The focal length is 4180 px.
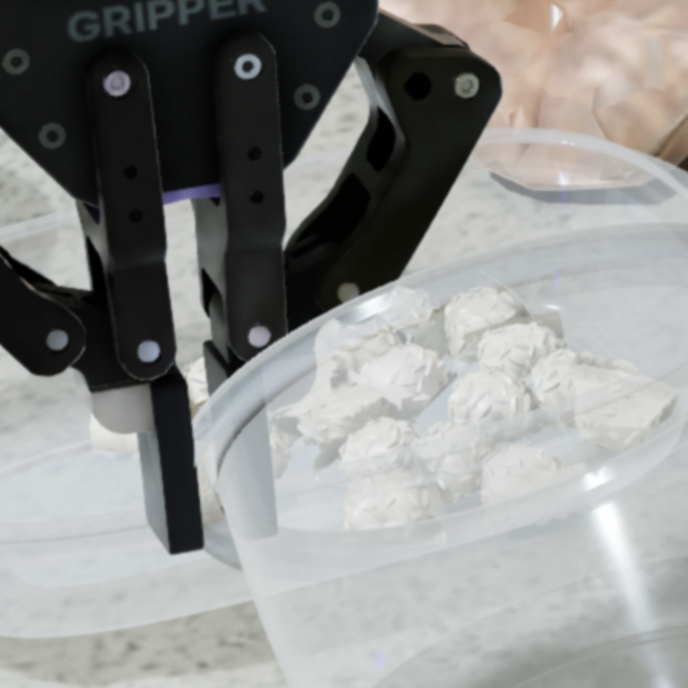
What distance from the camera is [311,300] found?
835mm

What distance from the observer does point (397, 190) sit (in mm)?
827

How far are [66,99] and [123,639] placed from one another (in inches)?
10.68

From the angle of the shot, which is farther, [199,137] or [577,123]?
[577,123]

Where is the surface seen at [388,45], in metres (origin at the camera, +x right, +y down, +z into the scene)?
(0.009, -0.059, 0.826)

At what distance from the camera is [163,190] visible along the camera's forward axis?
0.816 metres

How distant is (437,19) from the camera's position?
124.0cm

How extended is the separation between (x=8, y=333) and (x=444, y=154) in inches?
3.66

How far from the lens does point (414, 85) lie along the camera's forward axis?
823 mm

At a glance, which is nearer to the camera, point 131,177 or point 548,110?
point 131,177

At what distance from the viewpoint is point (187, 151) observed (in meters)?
0.814

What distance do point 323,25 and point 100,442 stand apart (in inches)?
12.69

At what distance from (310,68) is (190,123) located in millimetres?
26

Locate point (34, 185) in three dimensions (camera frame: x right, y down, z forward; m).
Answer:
(-0.092, -0.047, 1.251)

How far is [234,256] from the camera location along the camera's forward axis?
2.696 feet

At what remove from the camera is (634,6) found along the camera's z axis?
1.231 meters

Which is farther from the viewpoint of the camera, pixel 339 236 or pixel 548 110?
pixel 548 110

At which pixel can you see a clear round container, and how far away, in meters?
[444, 613], 0.792 meters
